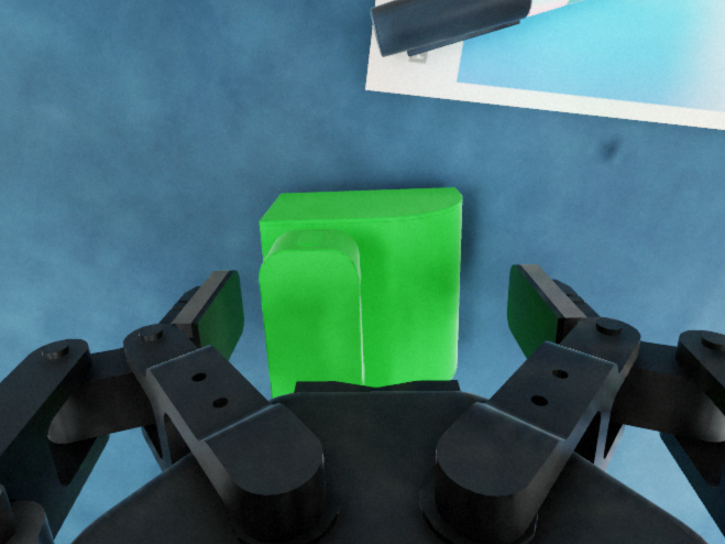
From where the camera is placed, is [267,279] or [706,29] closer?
[267,279]

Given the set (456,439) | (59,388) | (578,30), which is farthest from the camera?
(578,30)

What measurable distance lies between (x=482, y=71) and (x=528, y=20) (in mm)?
20

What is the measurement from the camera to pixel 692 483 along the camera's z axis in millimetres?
96

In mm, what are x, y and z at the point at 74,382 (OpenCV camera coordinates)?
(-59, 22, 95)

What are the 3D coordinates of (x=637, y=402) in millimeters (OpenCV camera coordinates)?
(57, 27, 102)

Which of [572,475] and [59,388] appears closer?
[572,475]

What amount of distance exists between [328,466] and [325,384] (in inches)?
0.83

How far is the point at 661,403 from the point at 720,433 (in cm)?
1.2

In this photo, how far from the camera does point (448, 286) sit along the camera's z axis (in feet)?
0.491

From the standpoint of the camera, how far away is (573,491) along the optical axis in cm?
6.7

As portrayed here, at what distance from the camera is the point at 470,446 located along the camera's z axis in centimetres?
6.3

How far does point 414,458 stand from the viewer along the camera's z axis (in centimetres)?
7.2

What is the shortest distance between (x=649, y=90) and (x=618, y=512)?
140 millimetres

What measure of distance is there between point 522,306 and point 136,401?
103mm

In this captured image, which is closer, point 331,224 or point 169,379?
point 169,379

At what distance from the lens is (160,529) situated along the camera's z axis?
62 mm

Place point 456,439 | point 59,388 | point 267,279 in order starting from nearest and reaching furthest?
point 456,439 < point 59,388 < point 267,279

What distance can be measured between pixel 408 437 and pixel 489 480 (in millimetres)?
20

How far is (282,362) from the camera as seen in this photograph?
129mm

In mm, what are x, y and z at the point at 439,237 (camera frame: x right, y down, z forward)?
(23, -11, 140)

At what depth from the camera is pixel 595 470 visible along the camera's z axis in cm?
7.0

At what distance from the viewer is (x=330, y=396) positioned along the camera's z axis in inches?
3.39
